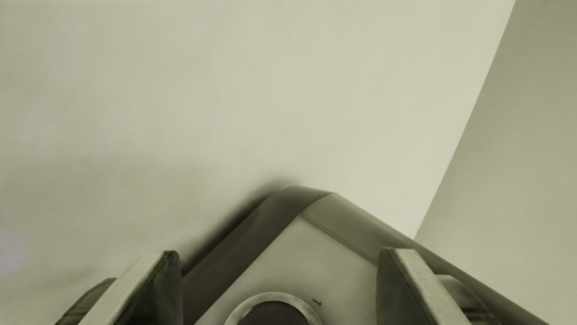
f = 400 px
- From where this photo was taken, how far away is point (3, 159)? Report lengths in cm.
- Around 7.7 cm.
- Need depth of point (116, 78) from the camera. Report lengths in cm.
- Around 8.9 cm.
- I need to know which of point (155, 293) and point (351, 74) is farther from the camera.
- Point (351, 74).
